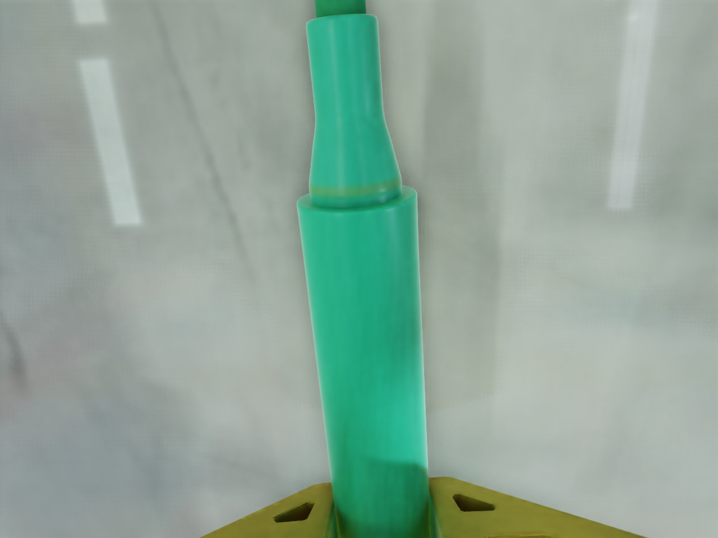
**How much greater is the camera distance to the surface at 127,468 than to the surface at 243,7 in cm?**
3.2 cm

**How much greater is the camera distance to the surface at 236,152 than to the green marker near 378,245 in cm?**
3.0 cm

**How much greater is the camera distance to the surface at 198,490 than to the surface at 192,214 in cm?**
2.1 cm

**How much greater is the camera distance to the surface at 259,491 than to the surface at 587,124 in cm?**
2.9 cm

